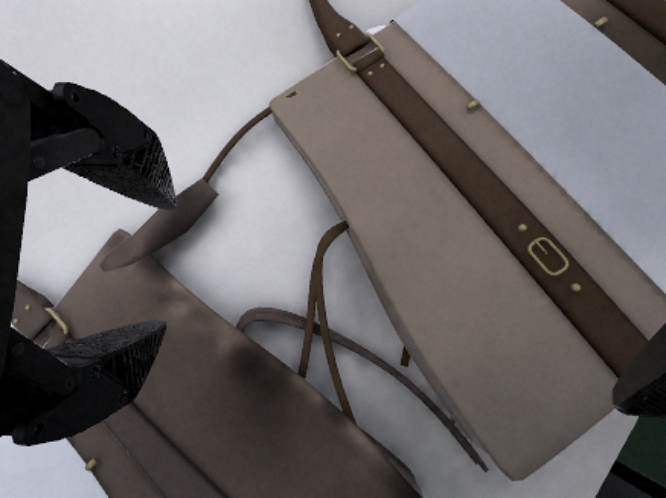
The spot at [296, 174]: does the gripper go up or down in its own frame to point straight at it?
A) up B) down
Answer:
A
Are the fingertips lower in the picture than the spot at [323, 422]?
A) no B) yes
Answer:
A
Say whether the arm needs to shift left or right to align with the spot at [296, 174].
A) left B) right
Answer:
B
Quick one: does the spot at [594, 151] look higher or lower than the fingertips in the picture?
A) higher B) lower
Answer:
A
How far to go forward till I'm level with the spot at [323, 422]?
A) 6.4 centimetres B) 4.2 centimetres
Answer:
A
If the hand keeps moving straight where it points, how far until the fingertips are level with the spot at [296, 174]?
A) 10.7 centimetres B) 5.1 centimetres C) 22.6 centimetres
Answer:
A
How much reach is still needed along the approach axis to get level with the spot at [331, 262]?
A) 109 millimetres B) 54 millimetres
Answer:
A
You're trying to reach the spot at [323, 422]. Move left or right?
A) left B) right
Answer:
B
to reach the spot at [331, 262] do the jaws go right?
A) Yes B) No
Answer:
A
